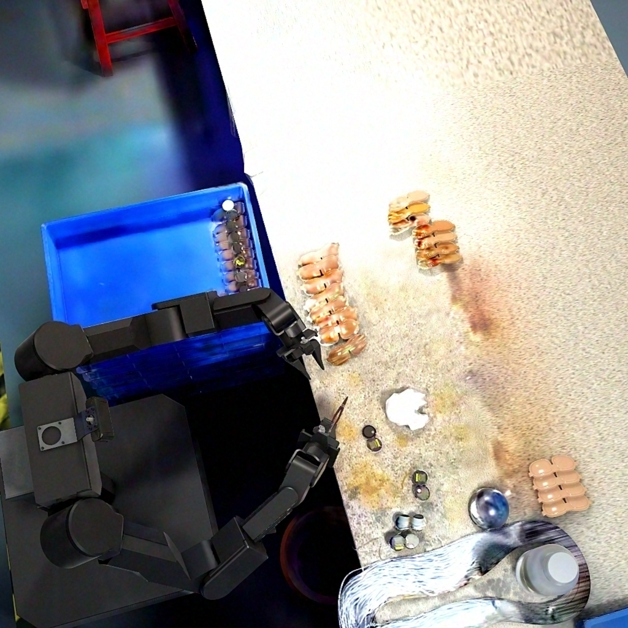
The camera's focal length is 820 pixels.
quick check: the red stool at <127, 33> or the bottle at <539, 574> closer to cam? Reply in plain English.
Out of the red stool at <127, 33> and the bottle at <539, 574>, closest to the camera is the bottle.

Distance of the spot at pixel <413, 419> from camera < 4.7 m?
yep

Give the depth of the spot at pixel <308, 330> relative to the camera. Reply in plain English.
The camera is separated from the spot at pixel <308, 330> by 2.06 m.

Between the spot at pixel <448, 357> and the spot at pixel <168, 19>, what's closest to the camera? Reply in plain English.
Of the spot at pixel <448, 357> and the spot at pixel <168, 19>, the shallower in depth is the spot at pixel <448, 357>.

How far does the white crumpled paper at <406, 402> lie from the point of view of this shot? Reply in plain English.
Along the camera's viewing axis, the white crumpled paper at <406, 402> is 2.12 m out.

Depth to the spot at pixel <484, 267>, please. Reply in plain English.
The estimated depth of the spot at pixel <484, 267> from the camera is 2.30 m.

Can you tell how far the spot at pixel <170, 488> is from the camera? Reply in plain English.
The range from the camera to the spot at pixel <170, 488> is 2.53 m.

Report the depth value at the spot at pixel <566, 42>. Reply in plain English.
The z-distance from the camera to the spot at pixel <566, 42> is 2.56 m.

